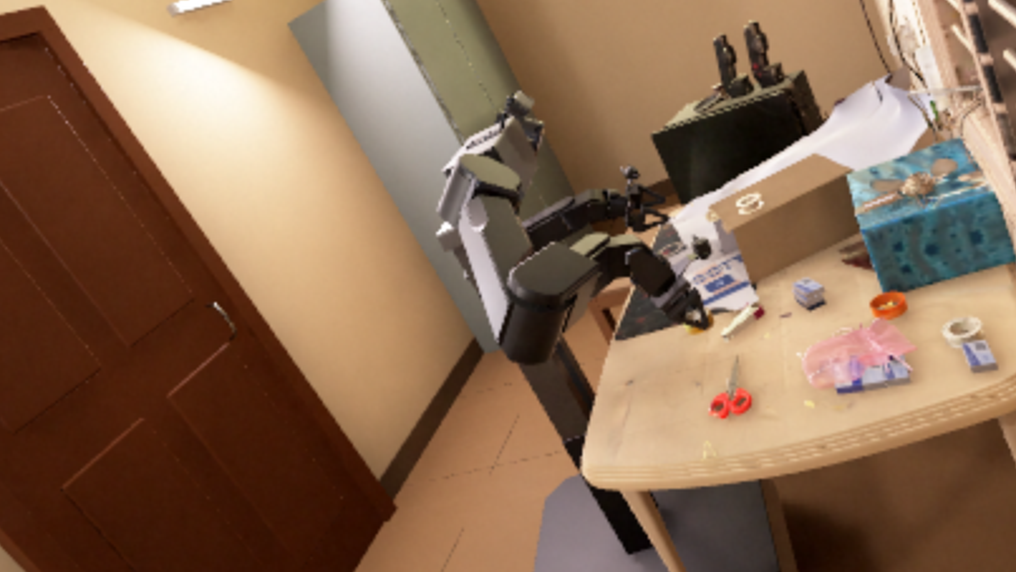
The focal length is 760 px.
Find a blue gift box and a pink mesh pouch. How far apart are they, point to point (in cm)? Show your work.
Blue gift box: at (929, 240), depth: about 125.2 cm
Pink mesh pouch: at (838, 356), depth: about 120.4 cm
Difference in the image plane: about 25.1 cm
Depth difference = 125.2 - 120.4 = 4.8 cm
Straight-line distance = sqrt(difference in the image plane^2 + depth difference^2) = sqrt(25.1^2 + 4.8^2) = 25.6 cm
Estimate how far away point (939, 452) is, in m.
1.95
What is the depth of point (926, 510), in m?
1.81
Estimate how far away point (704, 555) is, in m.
1.68
